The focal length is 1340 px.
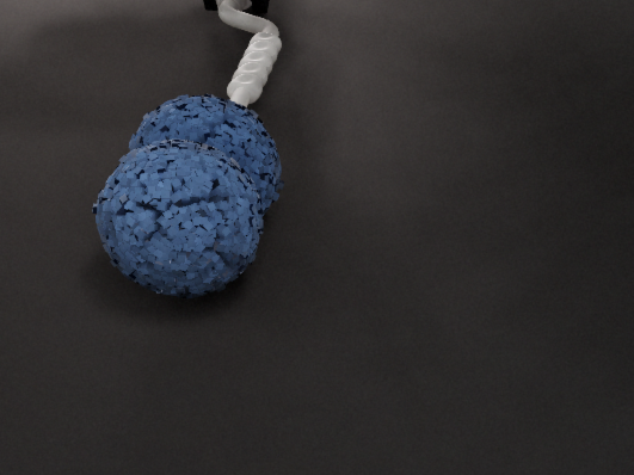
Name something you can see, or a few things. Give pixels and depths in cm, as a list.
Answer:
- brush [182,171]: 48.8 cm

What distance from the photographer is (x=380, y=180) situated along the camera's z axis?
59.3 centimetres

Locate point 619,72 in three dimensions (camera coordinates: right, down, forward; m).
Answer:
(0.152, -0.083, 0.669)

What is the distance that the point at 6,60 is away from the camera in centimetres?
68.1

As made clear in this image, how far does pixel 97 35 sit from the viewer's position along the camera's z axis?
702 mm

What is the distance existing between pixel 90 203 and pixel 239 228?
0.11 metres

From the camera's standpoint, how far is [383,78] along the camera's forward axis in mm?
665

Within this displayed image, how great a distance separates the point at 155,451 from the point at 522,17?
359 millimetres

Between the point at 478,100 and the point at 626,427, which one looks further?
the point at 478,100

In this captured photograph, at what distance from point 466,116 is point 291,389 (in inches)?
8.01

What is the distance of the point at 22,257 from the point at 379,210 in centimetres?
14.9

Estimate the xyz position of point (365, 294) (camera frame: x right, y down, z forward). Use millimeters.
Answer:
(19, 22, 529)

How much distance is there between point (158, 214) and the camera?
49.0cm

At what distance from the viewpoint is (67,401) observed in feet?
1.58

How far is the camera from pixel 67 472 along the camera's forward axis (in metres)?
0.46

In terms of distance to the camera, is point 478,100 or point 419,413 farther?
point 478,100

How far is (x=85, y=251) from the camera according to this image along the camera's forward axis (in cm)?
55.3
